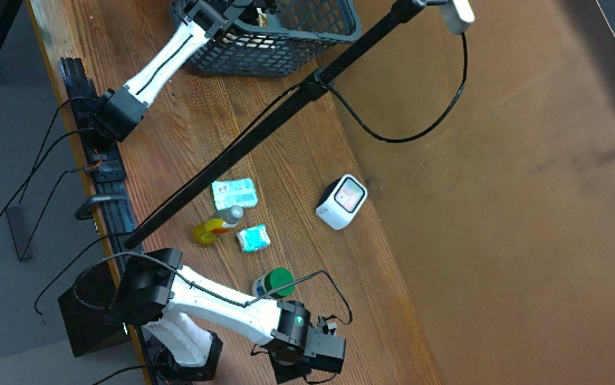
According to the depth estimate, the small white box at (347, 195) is 1.77 m from the camera.
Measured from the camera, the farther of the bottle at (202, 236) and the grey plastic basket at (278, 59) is the grey plastic basket.
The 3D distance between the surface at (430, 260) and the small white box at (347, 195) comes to 0.28 m.
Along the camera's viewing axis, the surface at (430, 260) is 1.75 m out.
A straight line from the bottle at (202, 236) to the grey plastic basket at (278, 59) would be 0.52 m long.
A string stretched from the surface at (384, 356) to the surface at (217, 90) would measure 0.81 m.
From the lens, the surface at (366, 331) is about 1.68 m away.
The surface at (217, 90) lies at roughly 1.70 m from the camera.
